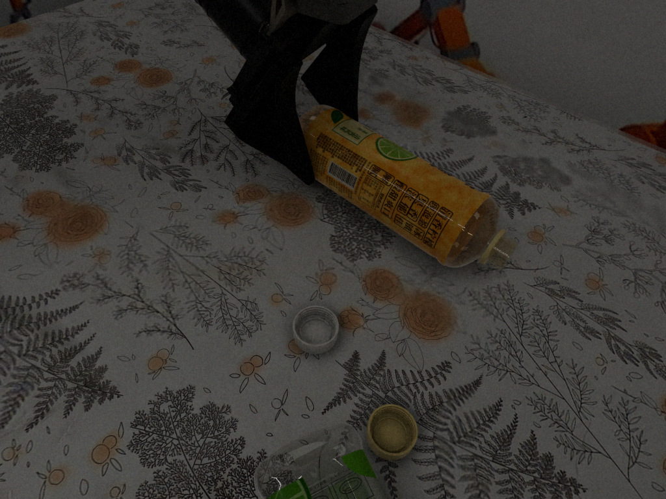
Measured point to point, the white bottle cap at pixel (324, 332) and the yellow bottle cap at pixel (387, 427) are eight centimetres apart.
Measured point to point, point (532, 462) and point (272, 384) are seventeen centimetres apart.
Measured point to point, point (339, 228) and point (629, 224) are twenty-six centimetres apart.
